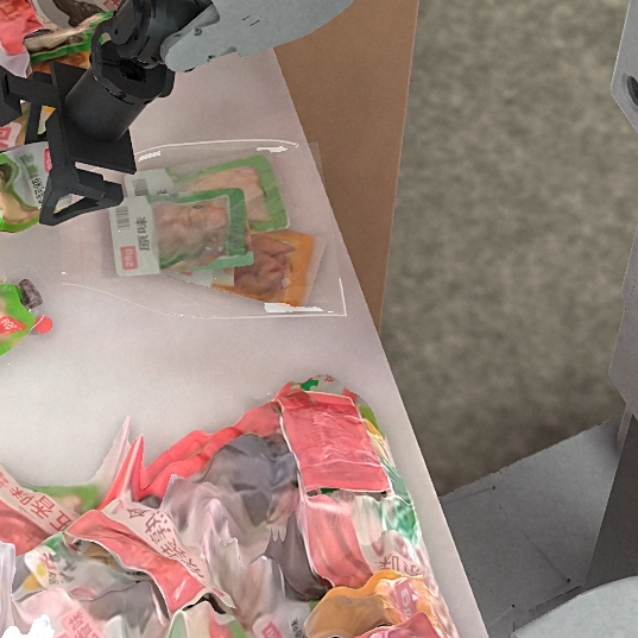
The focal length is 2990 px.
How far does the camera sit from the clear plastic bag at (166,238)? Answer in m.
2.64 meters
How far does the camera sit from the spot at (576,244)? Answer in m.
3.57 meters
How far does the camera sit from the spot at (57,94)? Answer in m.
2.49 meters
How far does the camera sit from the spot at (450,343)? Answer in m.
3.50 meters
How far does the camera sit from the spot at (229,595)? Answer in m.
2.44 meters
How far does the camera sit from the spot at (602,549)? Answer in m.
2.86 meters
